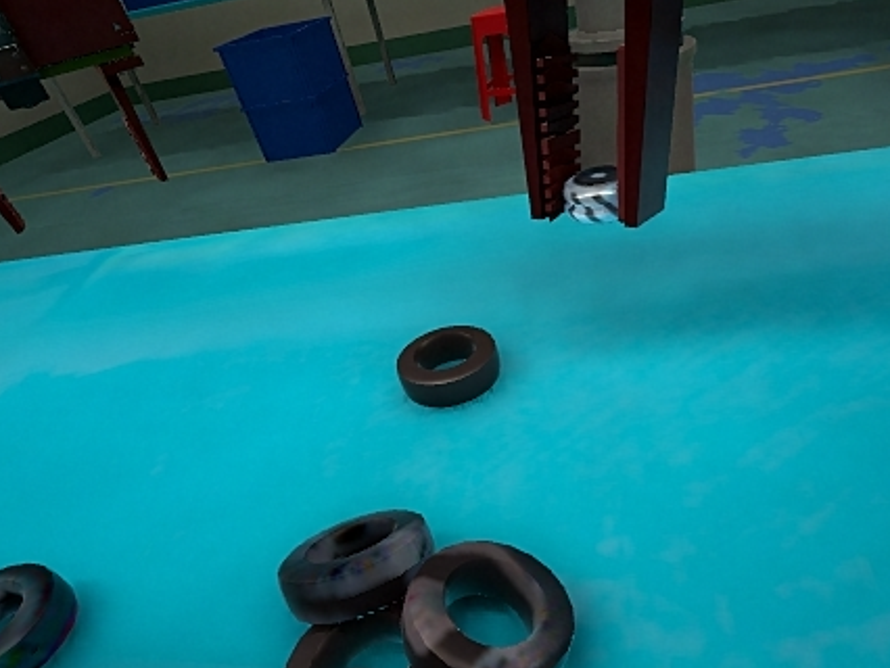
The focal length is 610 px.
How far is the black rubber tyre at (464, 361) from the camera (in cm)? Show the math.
True size: about 3.5 cm
Edge pixels: (401, 382), (499, 350)
Apparent size = sqrt((499 - 401)^2 + (382 - 350)^2) = 103 px
Distance from the camera = focal length * true size / apparent size = 610 * 3.5 / 103 = 20.7 cm
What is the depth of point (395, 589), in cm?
13.2
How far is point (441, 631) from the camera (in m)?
0.116
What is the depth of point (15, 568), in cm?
16.3
